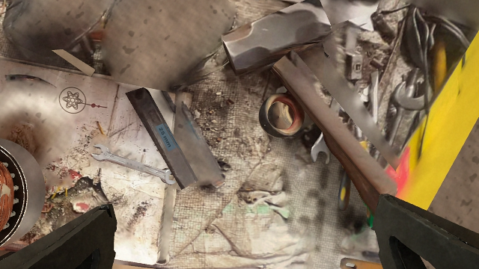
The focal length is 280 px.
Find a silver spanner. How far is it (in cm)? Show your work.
Position in the image: (144, 168)
Edges: (101, 153), (168, 177)
Span in pixels = √((168 - 101)² + (177 - 153)²) = 71 px
Actual span ≈ 9.3 cm
Distance = focal length · actual span / span in pixels = 280 · 9.3 / 71 = 36.7 cm
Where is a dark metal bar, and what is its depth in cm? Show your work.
Position in the image: (172, 155)
Edges: (135, 89), (190, 184)
Span in pixels = √((190 - 135)² + (184 - 89)²) = 110 px
Actual span ≈ 13.7 cm
Distance = focal length · actual span / span in pixels = 280 · 13.7 / 110 = 34.9 cm
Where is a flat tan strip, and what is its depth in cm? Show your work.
Position in the image: (86, 67)
Edges: (58, 50), (93, 73)
Span in pixels = √((93 - 58)² + (73 - 50)²) = 42 px
Actual span ≈ 5.8 cm
Distance = focal length · actual span / span in pixels = 280 · 5.8 / 42 = 38.7 cm
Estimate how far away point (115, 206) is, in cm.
35.8
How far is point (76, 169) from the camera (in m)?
0.36
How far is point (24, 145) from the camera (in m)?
0.36
